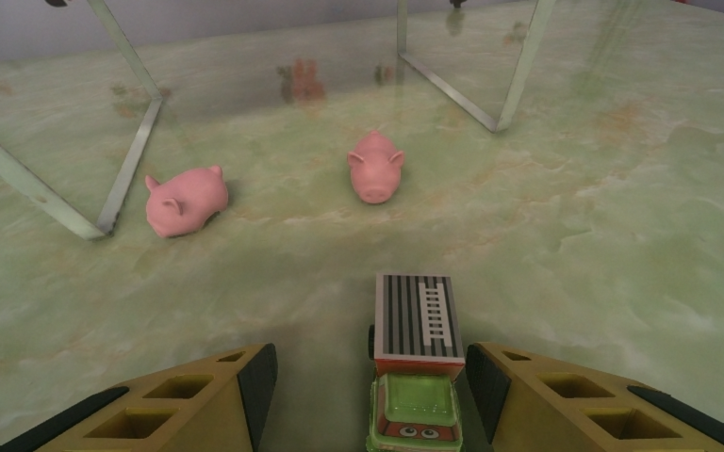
Q: Which way and how far, horizontally and vertically, to line the fingers up with the pink toy pig at pixel (x=196, y=202)? Write numbers in words.
A: left ninety-eight millimetres / up thirty-one millimetres
Q: Tell me how far into the scene the pink toy pig at pixel (x=196, y=202) sits, measured from the camera. Write numbers in words.
A: one hundred fifty-four millimetres
Q: what's the side-to-side gap from the fingers to the surface at (x=501, y=255)
Write numbers in words.
A: right sixty-seven millimetres
Q: Depth of the surface at (x=54, y=224) from the viewer? Write numbers in words.
A: one hundred seventy-seven millimetres
